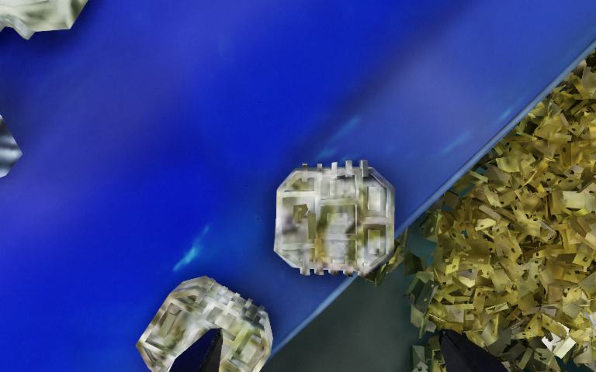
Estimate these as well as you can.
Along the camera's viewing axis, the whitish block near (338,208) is 6.7 in out.
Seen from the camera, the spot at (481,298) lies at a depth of 7.9 in.
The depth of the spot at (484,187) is 7.8 in.
